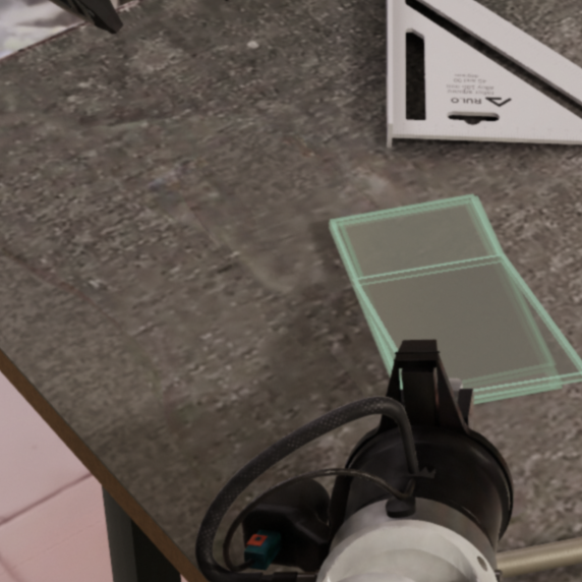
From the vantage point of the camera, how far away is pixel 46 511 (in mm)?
2210

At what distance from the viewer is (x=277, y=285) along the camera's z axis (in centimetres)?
131.4

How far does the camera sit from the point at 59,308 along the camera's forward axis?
4.279 feet

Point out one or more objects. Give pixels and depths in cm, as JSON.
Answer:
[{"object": "white speed square", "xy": [454, 76], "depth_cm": 143.2}]

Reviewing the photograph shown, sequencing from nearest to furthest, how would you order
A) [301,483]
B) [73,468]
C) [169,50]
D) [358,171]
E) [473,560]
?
[473,560]
[301,483]
[358,171]
[169,50]
[73,468]

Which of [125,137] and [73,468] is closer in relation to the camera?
[125,137]

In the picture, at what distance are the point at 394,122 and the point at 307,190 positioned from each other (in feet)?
0.24

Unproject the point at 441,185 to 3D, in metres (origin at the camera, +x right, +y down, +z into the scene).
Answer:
(0.091, -0.064, 1.374)

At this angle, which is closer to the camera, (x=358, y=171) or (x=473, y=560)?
(x=473, y=560)

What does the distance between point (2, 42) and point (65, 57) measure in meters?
1.02

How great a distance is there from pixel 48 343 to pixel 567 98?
1.232 feet

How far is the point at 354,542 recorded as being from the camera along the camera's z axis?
3.167ft

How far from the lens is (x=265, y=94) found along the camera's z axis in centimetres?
144.0

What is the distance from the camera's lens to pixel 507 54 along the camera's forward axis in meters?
1.45

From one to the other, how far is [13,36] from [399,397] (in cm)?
151.7

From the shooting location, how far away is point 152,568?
1.64 meters

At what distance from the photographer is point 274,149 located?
1.40 meters

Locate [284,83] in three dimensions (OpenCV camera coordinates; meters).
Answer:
(-0.004, -0.132, 1.447)
